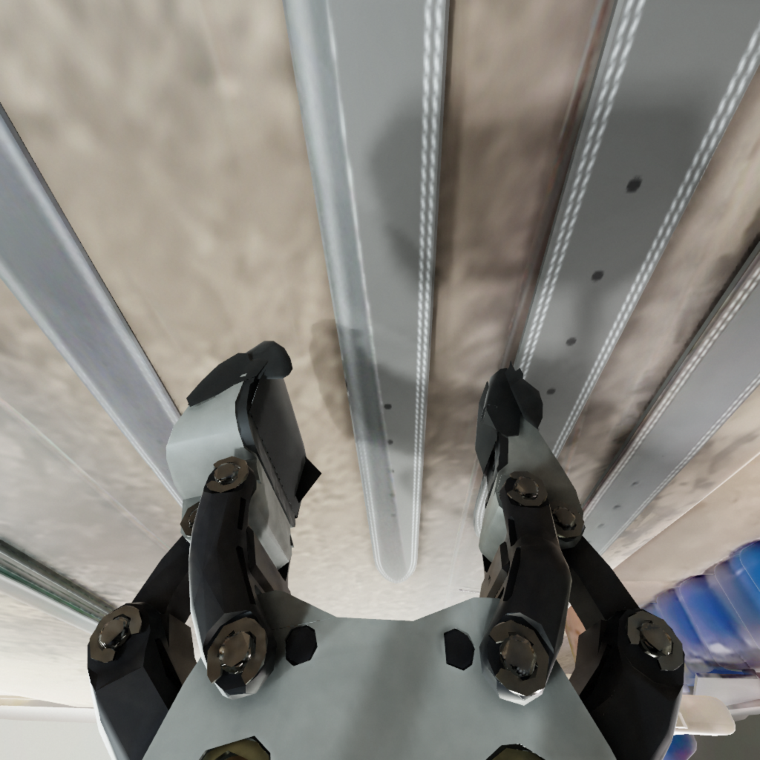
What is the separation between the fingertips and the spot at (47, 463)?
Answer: Looks like 21.4 cm.
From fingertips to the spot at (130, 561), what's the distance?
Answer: 32.1 cm away.
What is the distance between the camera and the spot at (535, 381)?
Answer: Maybe 14.4 cm.
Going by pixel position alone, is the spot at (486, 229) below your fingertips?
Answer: No.
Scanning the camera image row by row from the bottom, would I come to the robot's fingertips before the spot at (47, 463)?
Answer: No.
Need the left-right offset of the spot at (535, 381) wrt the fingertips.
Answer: 5.9 cm to the right.
